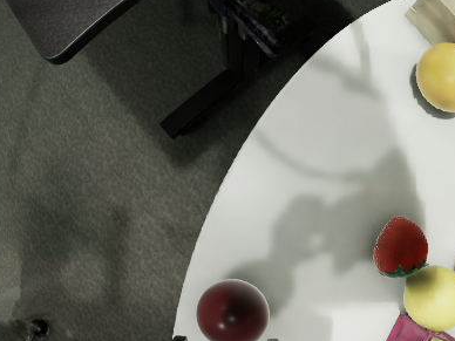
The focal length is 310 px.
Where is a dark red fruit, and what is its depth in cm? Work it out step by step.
Position in the image: (219, 309)
Endpoints: (207, 288), (258, 339)
Size in the image = sqrt((258 - 207)**2 + (339 - 288)**2) = 72 px
Physical size ~ 5.0 cm
Distance = focal length * physical size / size in the image = 310 * 5.0 / 72 = 21.5 cm
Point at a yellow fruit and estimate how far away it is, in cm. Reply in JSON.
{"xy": [453, 82], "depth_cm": 19.3}
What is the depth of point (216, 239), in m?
0.244
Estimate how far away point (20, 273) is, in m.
0.989
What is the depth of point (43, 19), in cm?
20.9
